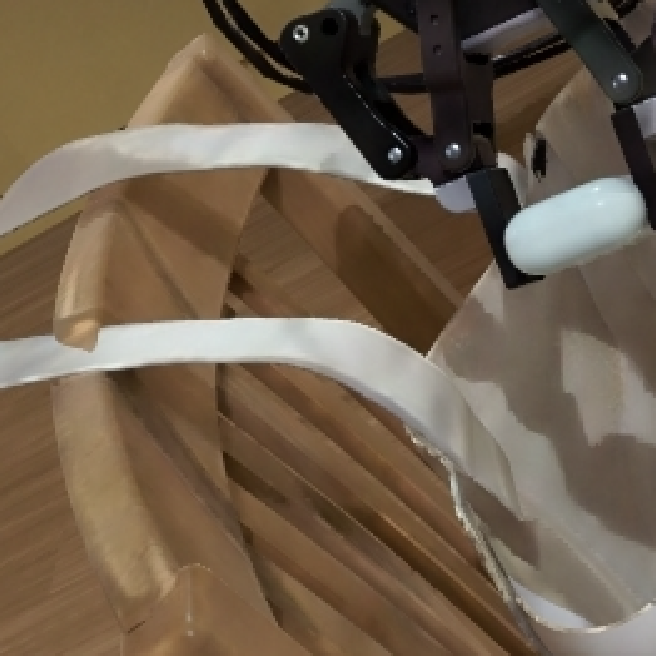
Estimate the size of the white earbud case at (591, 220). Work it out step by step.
Actual size ≈ 4.4 cm
Edge pixels: (508, 253), (645, 200)
Size in pixels = √((645 − 508)² + (253 − 200)²) = 147 px
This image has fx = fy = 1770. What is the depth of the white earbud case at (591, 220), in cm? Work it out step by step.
Distance from the camera = focal length × actual size ÷ size in pixels = 1770 × 4.4 ÷ 147 = 53.0 cm
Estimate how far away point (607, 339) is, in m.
0.721
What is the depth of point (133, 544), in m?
0.489
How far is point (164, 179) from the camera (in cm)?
73.9
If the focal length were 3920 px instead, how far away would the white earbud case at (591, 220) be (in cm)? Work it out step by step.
Distance from the camera = focal length × actual size ÷ size in pixels = 3920 × 4.4 ÷ 147 = 117.3 cm
